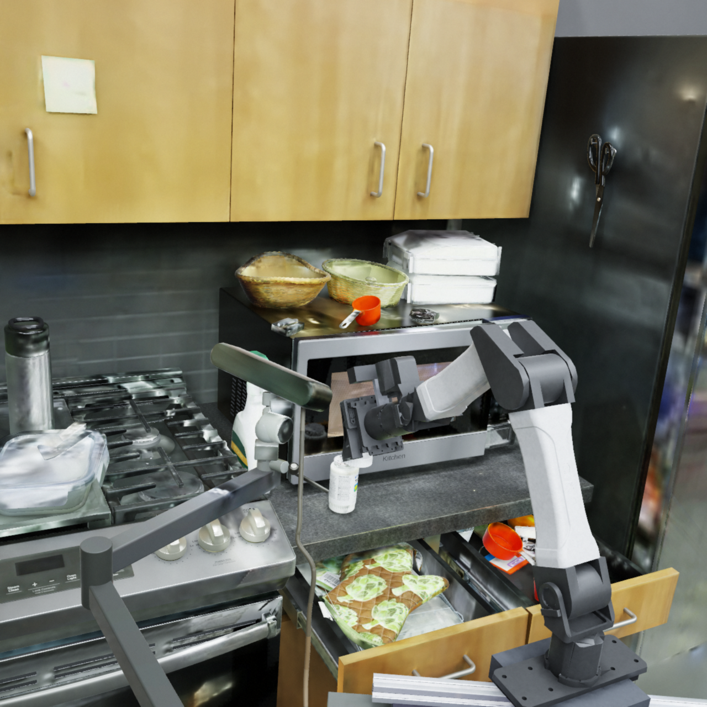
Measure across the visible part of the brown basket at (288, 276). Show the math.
Physical size: about 18.4 cm
Edge pixels: (238, 280), (330, 280)
Apparent size = 330 - 238 = 92 px
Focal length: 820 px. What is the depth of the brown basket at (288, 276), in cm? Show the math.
Depth = focal length * physical size / apparent size = 820 * 18.4 / 92 = 164.0 cm
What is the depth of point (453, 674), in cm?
128.0
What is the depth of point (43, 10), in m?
1.263
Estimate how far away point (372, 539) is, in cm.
149.2
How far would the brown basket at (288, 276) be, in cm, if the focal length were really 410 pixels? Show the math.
Depth = focal length * physical size / apparent size = 410 * 18.4 / 92 = 82.0 cm
